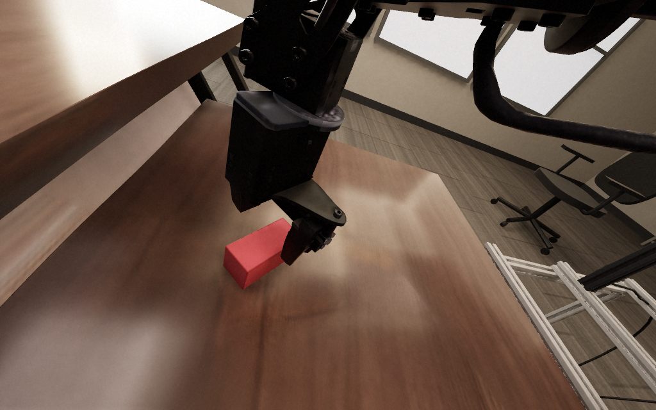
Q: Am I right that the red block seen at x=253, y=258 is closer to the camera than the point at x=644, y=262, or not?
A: Yes
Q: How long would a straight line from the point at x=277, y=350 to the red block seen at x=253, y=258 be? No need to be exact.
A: 7 cm
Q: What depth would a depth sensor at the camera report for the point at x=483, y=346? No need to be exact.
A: 24 cm
